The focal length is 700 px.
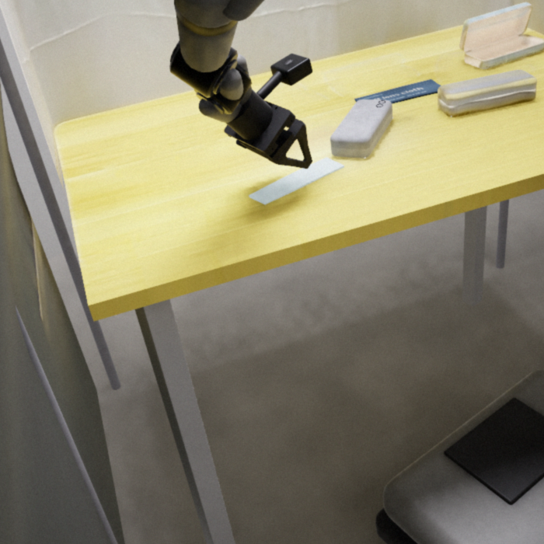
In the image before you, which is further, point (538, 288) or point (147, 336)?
point (538, 288)

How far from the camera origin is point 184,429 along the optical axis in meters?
1.042

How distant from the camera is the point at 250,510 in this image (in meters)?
1.456

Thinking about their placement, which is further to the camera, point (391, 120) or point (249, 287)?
point (249, 287)

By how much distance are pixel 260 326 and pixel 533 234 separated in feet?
2.954

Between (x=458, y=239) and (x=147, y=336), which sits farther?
(x=458, y=239)

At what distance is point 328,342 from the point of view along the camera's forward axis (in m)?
1.854

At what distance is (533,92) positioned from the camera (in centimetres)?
115.6

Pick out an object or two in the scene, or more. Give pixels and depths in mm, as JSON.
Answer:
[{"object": "blue glasses case", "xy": [487, 47], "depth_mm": 1360}]

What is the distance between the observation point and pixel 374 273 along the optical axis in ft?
6.822

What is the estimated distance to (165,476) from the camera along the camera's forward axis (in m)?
1.560

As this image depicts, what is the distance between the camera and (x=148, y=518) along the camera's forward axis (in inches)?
58.02

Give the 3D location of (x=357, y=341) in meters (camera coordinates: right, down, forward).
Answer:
(0.225, 0.184, 1.841)

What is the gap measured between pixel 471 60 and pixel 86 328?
4.269 ft

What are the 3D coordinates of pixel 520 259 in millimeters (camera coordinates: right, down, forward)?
(732, -38, 2043)

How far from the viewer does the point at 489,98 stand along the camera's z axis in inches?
45.05

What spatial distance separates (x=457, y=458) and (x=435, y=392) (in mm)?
421

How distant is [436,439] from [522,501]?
0.384m
